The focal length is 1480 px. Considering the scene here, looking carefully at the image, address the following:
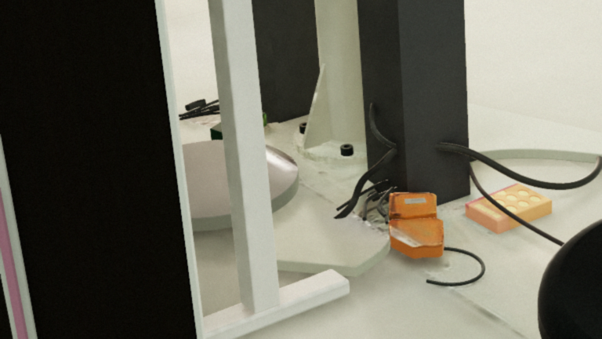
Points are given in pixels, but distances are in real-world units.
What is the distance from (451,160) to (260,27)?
0.571 metres

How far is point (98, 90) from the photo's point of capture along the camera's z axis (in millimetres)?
1501

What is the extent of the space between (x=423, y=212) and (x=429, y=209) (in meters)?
0.015

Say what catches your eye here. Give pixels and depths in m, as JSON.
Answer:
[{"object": "orange box", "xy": [422, 222], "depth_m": 2.631}]

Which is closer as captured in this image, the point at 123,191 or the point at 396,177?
the point at 123,191

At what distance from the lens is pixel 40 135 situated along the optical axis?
1682 mm

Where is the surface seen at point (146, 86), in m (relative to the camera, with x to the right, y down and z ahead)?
(-0.147, -0.079, 1.404)

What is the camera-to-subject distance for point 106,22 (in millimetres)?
1434

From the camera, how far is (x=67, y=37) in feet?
5.021

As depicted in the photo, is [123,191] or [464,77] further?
[464,77]

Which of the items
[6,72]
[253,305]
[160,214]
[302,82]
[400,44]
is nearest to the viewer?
[160,214]

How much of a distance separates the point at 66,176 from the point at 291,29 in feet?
4.853

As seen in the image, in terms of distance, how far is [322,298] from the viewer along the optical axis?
2.475 meters

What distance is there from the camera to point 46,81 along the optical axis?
1.618 meters

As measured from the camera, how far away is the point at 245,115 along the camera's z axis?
227.5cm

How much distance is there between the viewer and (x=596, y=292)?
5.093 feet

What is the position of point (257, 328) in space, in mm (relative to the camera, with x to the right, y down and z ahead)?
(-71, 260, 2420)

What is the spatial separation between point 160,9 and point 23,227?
0.591m
